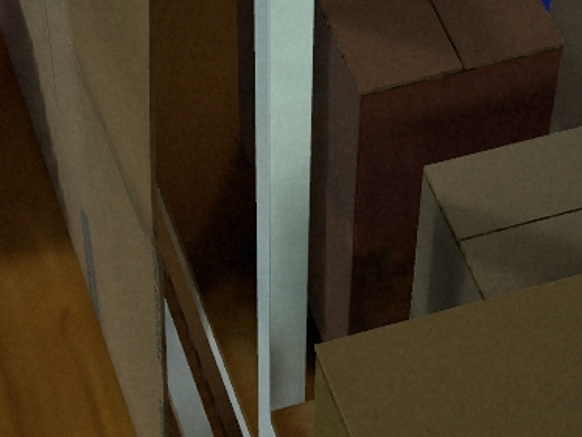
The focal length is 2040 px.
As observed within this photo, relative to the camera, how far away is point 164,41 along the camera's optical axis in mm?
1681

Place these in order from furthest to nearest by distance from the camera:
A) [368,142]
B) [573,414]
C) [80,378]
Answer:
[80,378], [368,142], [573,414]

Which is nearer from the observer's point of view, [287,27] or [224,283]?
[287,27]

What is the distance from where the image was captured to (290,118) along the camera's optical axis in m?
1.125

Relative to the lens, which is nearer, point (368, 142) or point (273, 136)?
point (273, 136)

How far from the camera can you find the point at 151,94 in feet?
4.487

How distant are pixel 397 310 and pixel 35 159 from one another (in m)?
0.748

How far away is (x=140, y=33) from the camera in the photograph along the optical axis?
1333 mm

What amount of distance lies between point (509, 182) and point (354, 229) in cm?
16.3

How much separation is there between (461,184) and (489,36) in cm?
11.0

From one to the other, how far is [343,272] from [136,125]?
182 millimetres

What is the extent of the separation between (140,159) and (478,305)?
0.416 metres

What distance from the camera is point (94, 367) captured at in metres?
1.903

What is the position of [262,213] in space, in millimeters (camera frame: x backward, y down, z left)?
(-1206, -3, 17)

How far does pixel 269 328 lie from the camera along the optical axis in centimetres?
127.8

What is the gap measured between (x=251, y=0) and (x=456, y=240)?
1.165ft

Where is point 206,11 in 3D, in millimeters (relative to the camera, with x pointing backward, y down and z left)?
(-1702, -172, 71)

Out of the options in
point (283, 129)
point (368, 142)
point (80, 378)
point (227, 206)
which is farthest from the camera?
point (80, 378)

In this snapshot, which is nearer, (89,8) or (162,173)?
(89,8)

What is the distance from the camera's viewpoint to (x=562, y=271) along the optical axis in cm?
113.7

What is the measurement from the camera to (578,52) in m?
2.195

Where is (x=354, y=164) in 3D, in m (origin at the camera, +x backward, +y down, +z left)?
(-1.268, -0.034, -0.039)

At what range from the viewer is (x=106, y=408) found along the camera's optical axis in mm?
1875
